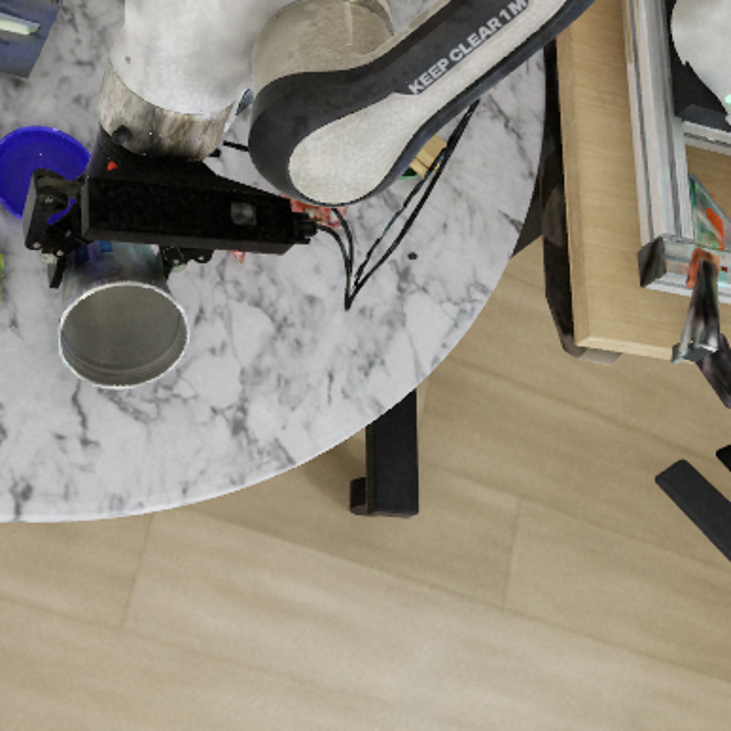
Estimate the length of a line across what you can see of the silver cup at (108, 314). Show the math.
Physical span ≈ 9.2 cm
Edges: (60, 314), (185, 314)
Apparent span = 185 - 60 = 125 px
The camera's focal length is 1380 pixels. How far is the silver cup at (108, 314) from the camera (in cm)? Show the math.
Depth = focal length × physical span / apparent span = 1380 × 9.2 / 125 = 101.6 cm
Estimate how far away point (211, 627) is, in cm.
184.2
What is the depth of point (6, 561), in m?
1.742
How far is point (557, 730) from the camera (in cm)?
204.5
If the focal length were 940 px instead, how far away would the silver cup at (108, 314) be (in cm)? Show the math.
Depth = focal length × physical span / apparent span = 940 × 9.2 / 125 = 69.2 cm
